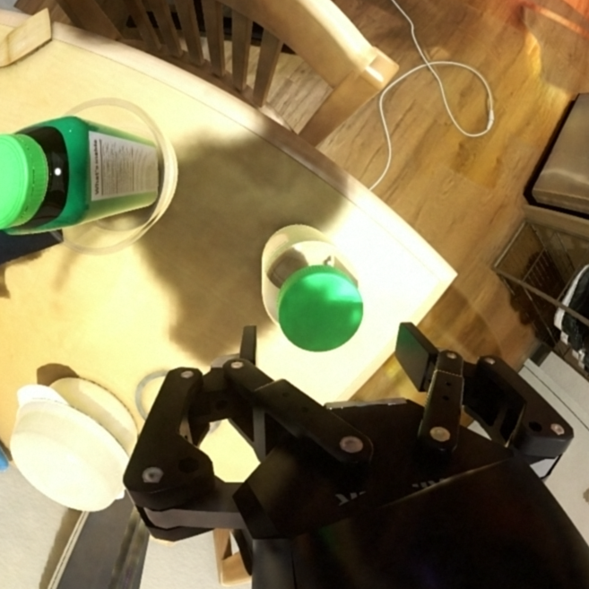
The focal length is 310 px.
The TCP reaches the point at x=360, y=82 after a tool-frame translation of 4.6 cm to the right, 17.8 cm up and 10.9 cm forward.
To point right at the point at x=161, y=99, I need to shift 14.8 cm to the left and 18.8 cm up.
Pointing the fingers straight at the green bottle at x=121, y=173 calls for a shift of 14.8 cm to the left and 9.7 cm up.
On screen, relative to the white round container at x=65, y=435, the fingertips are higher.
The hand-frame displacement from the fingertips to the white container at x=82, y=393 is 29.5 cm to the left, 17.7 cm down and 16.2 cm forward.
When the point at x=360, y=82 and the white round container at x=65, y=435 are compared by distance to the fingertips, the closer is the point at x=360, y=82.
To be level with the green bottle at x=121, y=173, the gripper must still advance 8.2 cm.
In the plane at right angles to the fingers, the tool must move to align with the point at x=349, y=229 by 6.0 cm to the right and 3.7 cm up.
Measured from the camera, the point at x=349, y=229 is 33.6 cm away.
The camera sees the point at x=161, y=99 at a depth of 27.5 cm.
